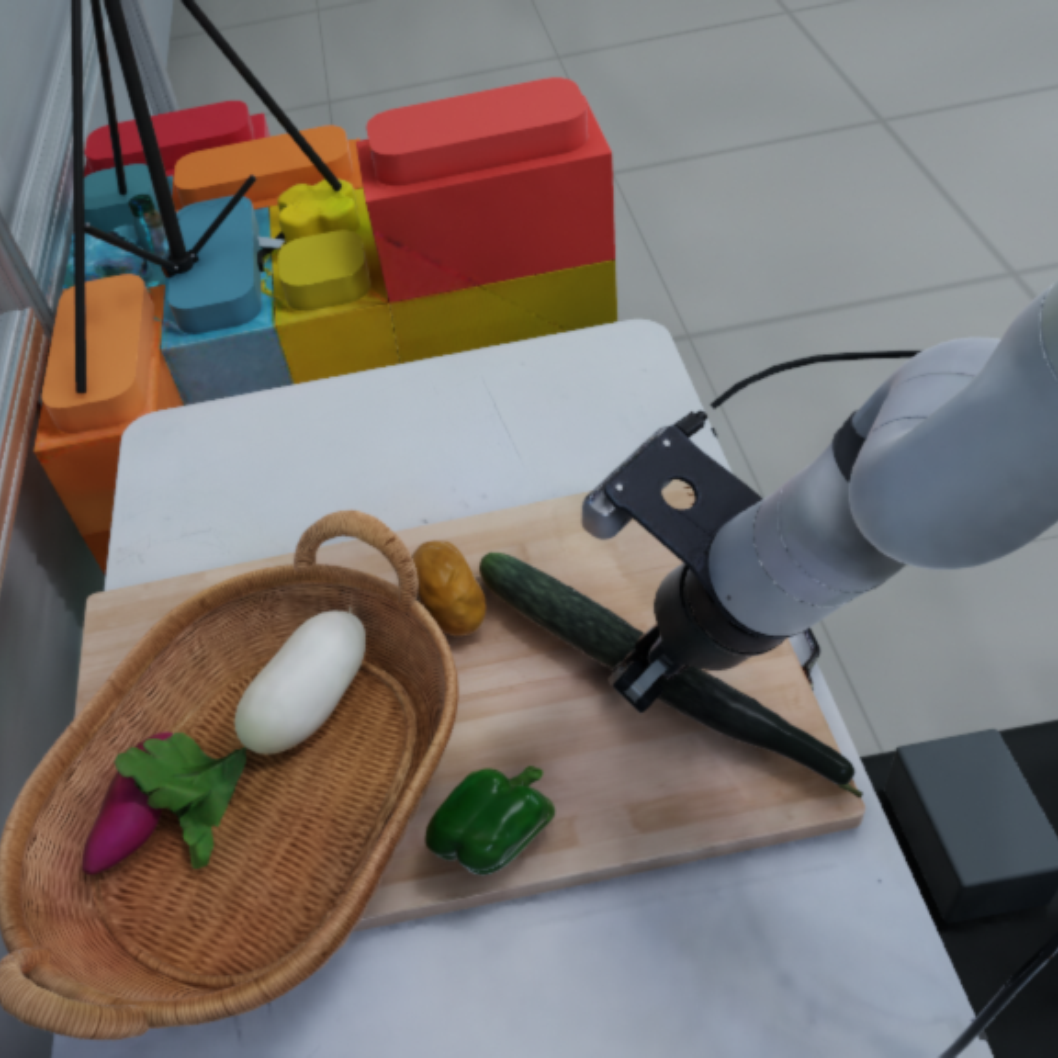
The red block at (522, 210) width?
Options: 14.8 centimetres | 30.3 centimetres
30.3 centimetres
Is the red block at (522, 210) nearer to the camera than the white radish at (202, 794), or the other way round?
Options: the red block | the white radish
the white radish
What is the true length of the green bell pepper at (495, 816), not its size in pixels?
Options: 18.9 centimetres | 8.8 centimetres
8.8 centimetres
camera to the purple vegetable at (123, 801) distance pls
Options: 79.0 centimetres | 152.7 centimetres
79.0 centimetres
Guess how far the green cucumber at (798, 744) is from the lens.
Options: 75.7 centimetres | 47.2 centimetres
75.7 centimetres
